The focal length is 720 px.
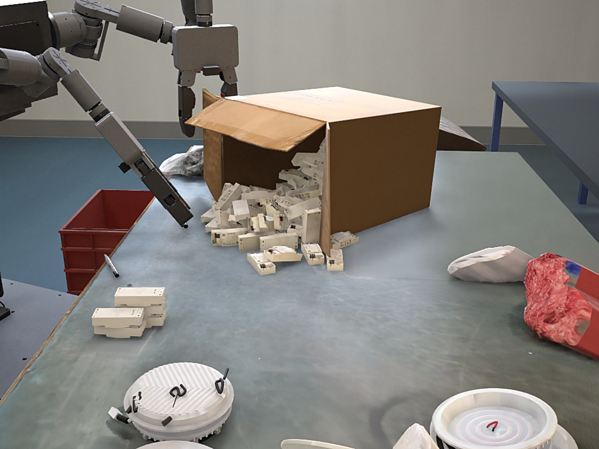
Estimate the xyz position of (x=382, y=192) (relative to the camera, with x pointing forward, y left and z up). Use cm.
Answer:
(188.0, -21.6, 8.3)

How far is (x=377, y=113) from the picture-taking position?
1.805m

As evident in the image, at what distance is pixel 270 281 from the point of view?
5.273 ft

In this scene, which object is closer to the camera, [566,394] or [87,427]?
[87,427]

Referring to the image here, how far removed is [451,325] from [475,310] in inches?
3.48

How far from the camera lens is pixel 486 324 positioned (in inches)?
56.40

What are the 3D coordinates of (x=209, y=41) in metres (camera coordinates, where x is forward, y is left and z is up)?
(1.971, 0.245, 0.500)

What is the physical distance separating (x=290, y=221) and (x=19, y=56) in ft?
2.349

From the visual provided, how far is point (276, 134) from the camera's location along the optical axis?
167.4 centimetres

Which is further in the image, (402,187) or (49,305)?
(49,305)

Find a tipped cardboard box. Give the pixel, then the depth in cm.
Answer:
(369,176), 182.9 cm

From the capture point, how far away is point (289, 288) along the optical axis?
1.576 metres

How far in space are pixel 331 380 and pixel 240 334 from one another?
0.231 m

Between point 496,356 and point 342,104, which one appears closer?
point 496,356

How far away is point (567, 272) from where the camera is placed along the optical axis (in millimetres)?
1471

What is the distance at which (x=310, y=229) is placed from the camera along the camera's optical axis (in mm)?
1732

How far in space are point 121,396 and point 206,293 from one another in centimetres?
38.3

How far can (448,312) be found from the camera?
4.850ft
